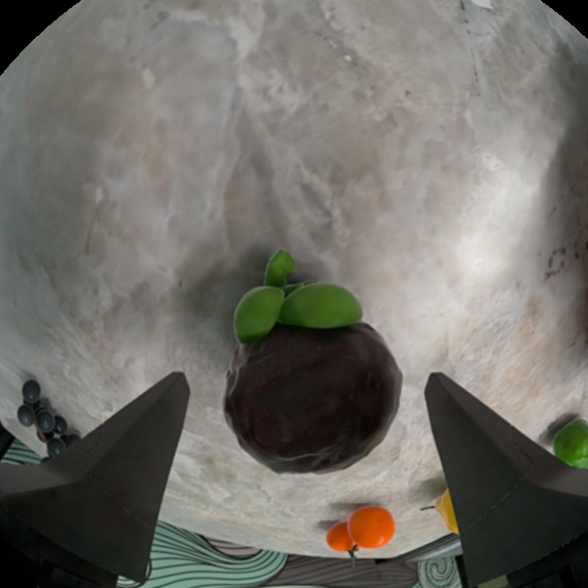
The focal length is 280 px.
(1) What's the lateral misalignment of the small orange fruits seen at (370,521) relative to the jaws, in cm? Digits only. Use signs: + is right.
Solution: 5.2
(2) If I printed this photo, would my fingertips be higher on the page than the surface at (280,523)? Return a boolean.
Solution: true
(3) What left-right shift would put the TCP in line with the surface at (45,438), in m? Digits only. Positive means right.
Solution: -0.227
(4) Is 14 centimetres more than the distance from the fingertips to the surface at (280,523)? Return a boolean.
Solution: false
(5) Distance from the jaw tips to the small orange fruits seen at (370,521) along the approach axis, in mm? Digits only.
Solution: 10
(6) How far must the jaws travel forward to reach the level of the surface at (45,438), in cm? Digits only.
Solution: 0.6
